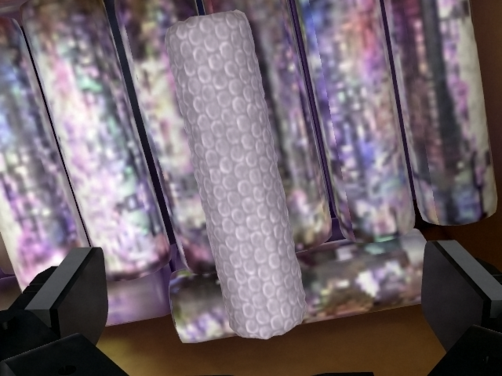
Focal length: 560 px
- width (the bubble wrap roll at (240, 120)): 6.3cm.
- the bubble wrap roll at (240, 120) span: 24.3cm.
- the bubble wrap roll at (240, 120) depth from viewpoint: 40.9cm.
